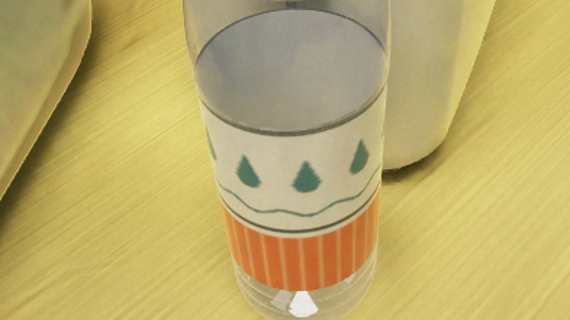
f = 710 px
<question>How far is the clear plastic water bottle @ (270, 126) from where the picture was taken (mm)?</question>
<answer>207 mm</answer>
<question>What's the difference between how far the spot at (112, 283) is and how far the spot at (241, 242) is from the camera (mm)?</question>
<answer>62 mm</answer>
<question>how far is it the clear plastic water bottle @ (270, 126) to the spot at (509, 278)
(Unit: mm)</question>
<answer>164 mm</answer>
<question>The spot at (229, 194) is it farther from camera than the spot at (34, 76)? Reply YES or NO.</question>
<answer>NO</answer>
